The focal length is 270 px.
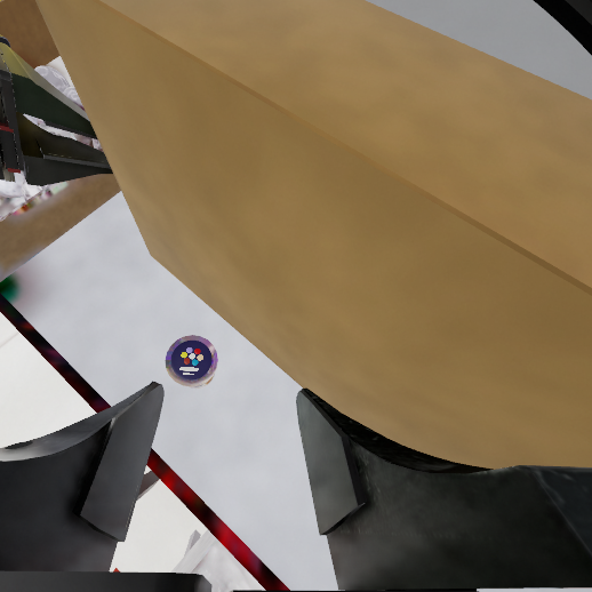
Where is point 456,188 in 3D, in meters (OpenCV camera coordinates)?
(0.042, -0.028, 0.092)

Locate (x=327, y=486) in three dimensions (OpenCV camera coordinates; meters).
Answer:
(0.010, 0.074, 0.097)

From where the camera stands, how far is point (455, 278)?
0.334 ft

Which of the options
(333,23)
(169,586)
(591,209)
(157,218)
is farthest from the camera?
(157,218)

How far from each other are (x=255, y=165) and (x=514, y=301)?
0.102 m

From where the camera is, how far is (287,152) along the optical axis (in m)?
0.106

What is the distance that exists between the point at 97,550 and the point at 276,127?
156mm

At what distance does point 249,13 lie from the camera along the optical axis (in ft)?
0.397

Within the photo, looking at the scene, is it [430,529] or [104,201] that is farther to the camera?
[104,201]

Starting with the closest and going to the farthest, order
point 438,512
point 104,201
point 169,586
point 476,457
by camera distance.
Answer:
point 169,586 → point 438,512 → point 476,457 → point 104,201

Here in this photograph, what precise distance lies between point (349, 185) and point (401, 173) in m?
0.016

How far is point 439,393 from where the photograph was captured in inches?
5.82

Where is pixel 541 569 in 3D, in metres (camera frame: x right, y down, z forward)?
(0.030, 0.036, 0.037)

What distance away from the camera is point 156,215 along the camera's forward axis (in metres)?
0.216

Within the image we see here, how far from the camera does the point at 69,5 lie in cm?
11.9

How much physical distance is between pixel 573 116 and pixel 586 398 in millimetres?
94

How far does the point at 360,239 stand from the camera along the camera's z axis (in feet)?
0.370

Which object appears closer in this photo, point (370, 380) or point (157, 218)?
point (370, 380)

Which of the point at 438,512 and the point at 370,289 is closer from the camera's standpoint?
the point at 438,512

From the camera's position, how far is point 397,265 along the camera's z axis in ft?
0.365

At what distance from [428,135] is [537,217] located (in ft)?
0.129

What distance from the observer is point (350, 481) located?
3.14 inches

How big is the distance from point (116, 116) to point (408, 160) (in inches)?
6.54
